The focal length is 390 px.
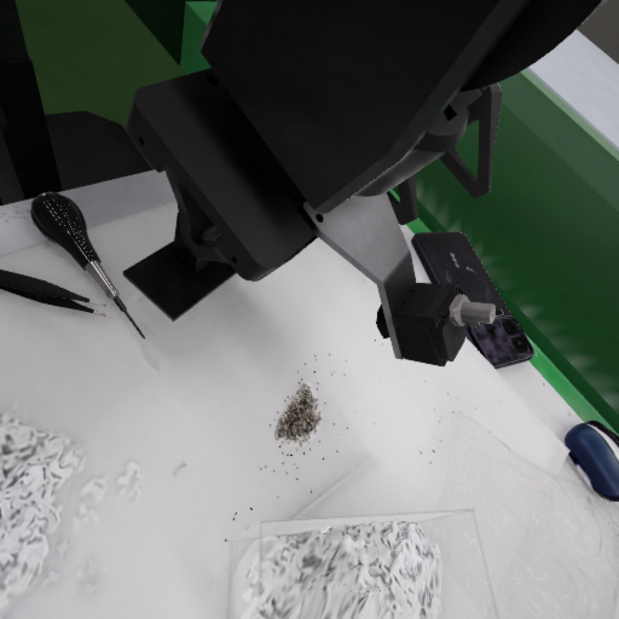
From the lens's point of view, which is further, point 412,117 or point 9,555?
point 9,555

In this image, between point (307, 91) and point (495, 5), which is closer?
point (495, 5)

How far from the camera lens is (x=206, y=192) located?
116 mm

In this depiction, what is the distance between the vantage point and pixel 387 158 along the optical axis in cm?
9.1

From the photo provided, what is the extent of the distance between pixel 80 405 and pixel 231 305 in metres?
0.115

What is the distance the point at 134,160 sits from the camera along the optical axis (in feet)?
3.115

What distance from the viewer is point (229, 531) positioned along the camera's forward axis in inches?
8.63

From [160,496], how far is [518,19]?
0.806 feet

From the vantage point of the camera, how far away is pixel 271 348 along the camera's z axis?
11.19 inches

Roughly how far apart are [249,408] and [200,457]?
43mm

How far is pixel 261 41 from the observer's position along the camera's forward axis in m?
0.091

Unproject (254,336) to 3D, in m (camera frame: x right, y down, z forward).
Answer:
(-0.040, 0.020, 0.284)

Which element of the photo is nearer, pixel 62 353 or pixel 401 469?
pixel 62 353

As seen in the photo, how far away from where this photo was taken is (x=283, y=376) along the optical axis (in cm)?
27.7

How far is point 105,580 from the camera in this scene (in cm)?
19.1

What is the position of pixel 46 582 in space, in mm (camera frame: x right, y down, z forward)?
(-123, 127, 181)
